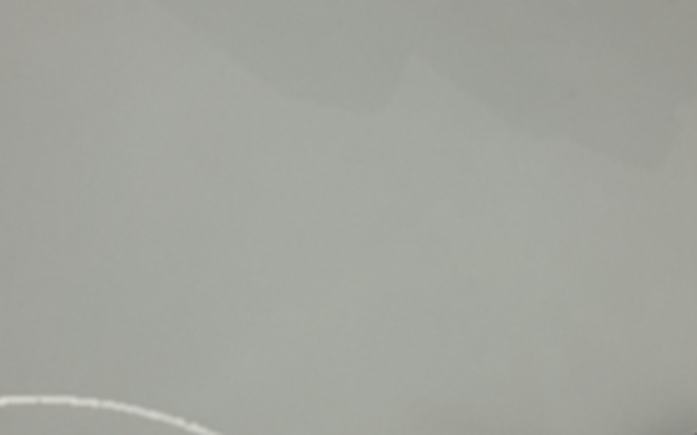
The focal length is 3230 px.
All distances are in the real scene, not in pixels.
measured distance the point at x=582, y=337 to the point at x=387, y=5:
8.1 centimetres
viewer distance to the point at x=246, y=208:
65.4 centimetres
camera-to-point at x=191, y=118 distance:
66.0 centimetres
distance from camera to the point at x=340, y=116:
65.9 centimetres
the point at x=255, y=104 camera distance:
66.0 centimetres
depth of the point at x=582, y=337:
64.3 centimetres
